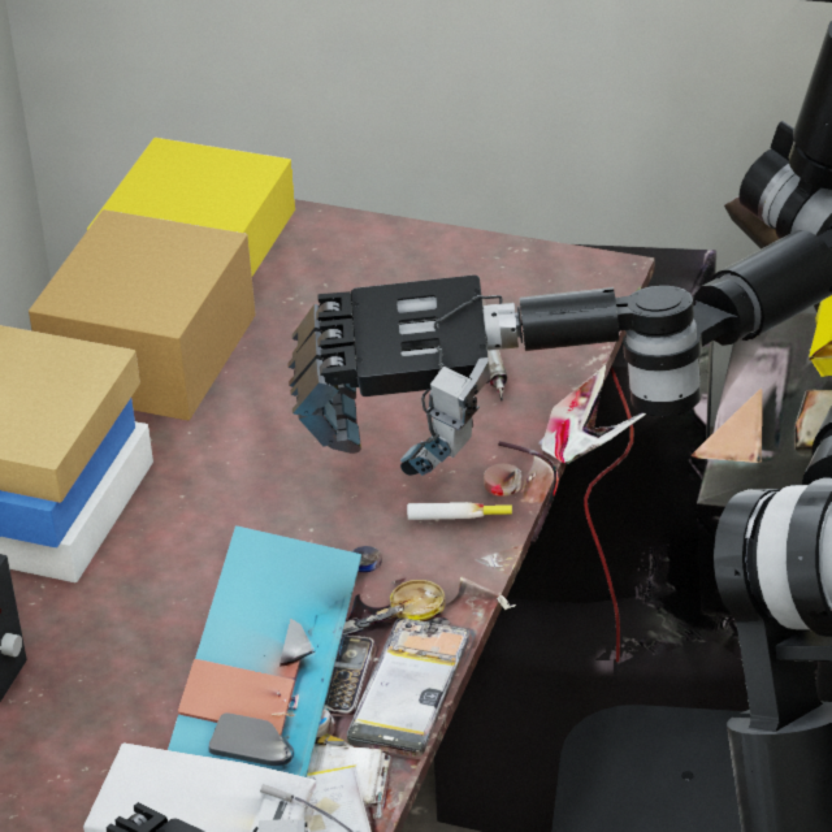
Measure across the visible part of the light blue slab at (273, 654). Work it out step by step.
Physical span: about 12.5 cm
Endpoints: (201, 636), (332, 669)
Span in pixels = sqrt((332 - 201)^2 + (669 - 636)^2) = 135 px
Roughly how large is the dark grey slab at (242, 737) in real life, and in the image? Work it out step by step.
Physical span: about 6.7 cm
Endpoints: (213, 732), (287, 746)
Span in pixels = sqrt((287 - 213)^2 + (746 - 732)^2) = 75 px
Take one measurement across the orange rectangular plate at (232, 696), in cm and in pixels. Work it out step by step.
Physical span: about 9.5 cm
Endpoints: (185, 686), (288, 708)
Span in pixels = sqrt((288 - 185)^2 + (708 - 686)^2) = 105 px
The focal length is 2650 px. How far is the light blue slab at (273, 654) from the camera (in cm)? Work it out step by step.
Depth = focal length * physical span / span in pixels = 2650 * 12.5 / 135 = 245.4 cm
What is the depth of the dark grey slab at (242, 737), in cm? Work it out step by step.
Depth = focal length * physical span / span in pixels = 2650 * 6.7 / 75 = 236.7 cm
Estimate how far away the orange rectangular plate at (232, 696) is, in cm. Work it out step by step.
Depth = focal length * physical span / span in pixels = 2650 * 9.5 / 105 = 239.8 cm
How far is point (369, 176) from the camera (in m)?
3.686
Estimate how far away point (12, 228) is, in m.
3.665
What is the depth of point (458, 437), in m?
2.440
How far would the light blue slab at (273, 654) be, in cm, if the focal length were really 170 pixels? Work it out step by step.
Depth = focal length * physical span / span in pixels = 170 * 12.5 / 135 = 15.7 cm
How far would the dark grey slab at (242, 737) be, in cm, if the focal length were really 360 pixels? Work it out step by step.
Depth = focal length * physical span / span in pixels = 360 * 6.7 / 75 = 32.2 cm
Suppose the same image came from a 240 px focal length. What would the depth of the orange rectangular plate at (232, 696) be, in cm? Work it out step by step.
Depth = focal length * physical span / span in pixels = 240 * 9.5 / 105 = 21.7 cm
